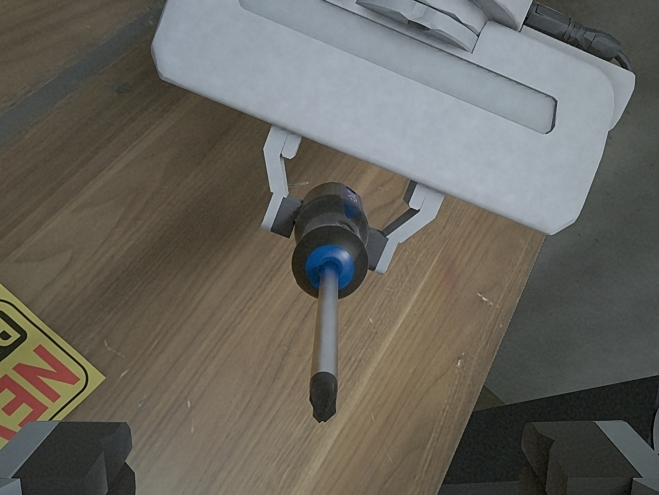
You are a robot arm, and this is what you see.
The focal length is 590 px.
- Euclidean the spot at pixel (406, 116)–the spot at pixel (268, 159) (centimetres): 6.4
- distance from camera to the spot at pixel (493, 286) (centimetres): 64.7
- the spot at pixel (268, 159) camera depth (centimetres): 26.4
